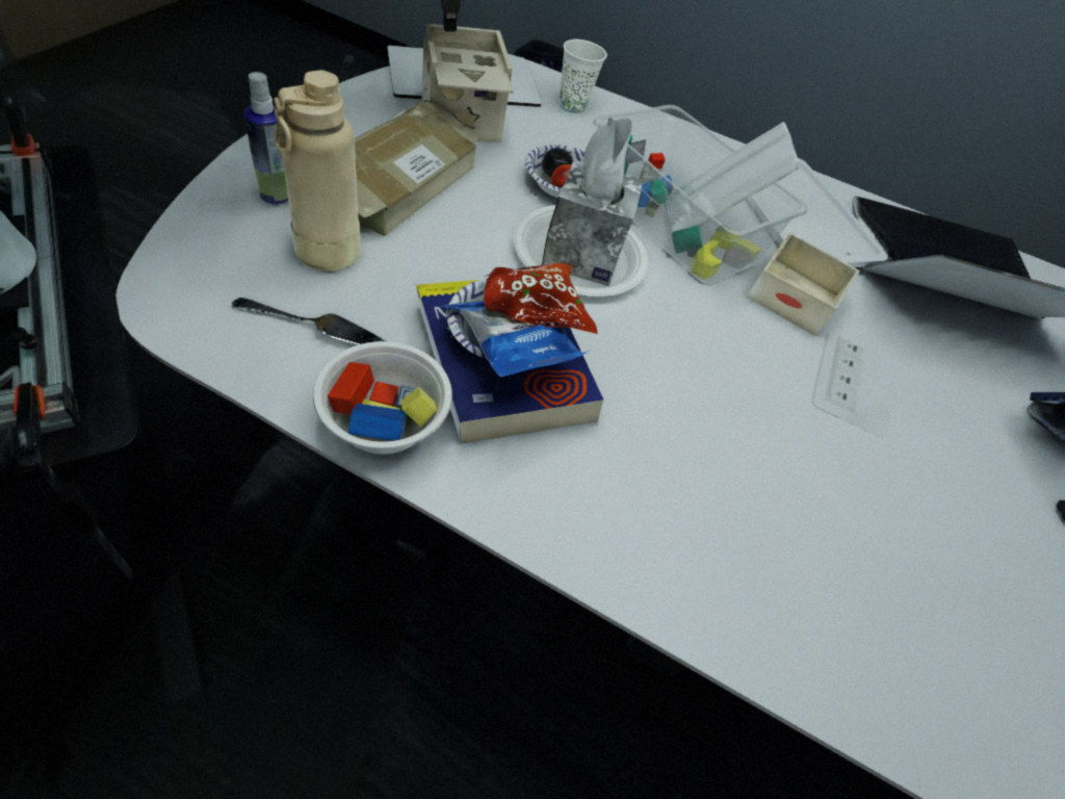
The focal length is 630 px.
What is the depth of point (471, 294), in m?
0.830
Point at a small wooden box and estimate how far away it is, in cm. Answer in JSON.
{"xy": [810, 274], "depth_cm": 109.9}
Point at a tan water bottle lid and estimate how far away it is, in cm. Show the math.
Pixel: (323, 111)
Edge pixels: (292, 86), (316, 129)
Apparent size = sqrt((316 - 292)^2 + (129 - 86)^2) = 49 px
True size: about 5.8 cm
Distance = focal length * true size / apparent size = 630 * 5.8 / 49 = 74.6 cm
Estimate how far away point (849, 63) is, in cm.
213.6
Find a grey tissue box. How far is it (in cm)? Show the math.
Pixel: (600, 223)
Edge pixels: (554, 209), (627, 234)
Apparent size = sqrt((627 - 554)^2 + (234 - 209)^2) = 77 px
True size: about 11.3 cm
Distance = focal length * true size / apparent size = 630 * 11.3 / 77 = 92.5 cm
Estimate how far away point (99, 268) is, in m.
0.833
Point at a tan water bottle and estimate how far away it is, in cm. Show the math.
Pixel: (314, 175)
Edge pixels: (288, 195), (356, 191)
Apparent size = sqrt((356 - 288)^2 + (195 - 191)^2) = 68 px
True size: about 8.8 cm
Distance = focal length * true size / apparent size = 630 * 8.8 / 68 = 81.5 cm
